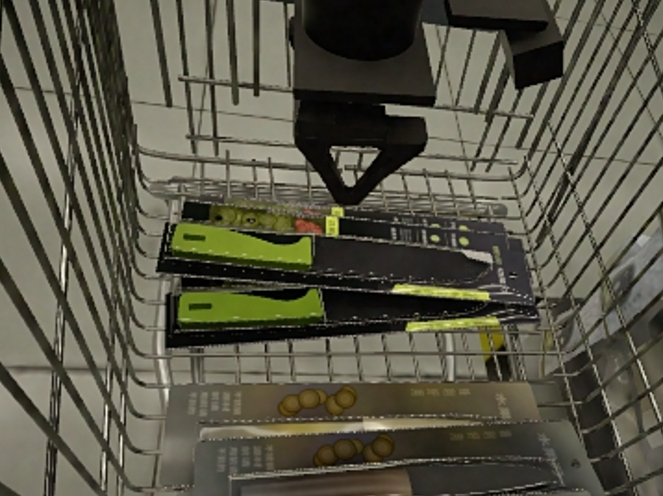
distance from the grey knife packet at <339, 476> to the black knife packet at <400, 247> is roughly 21 cm
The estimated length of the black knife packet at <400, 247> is 33 cm.
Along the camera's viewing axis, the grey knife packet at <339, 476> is 35 cm out.
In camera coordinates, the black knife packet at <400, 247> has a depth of 49 cm.
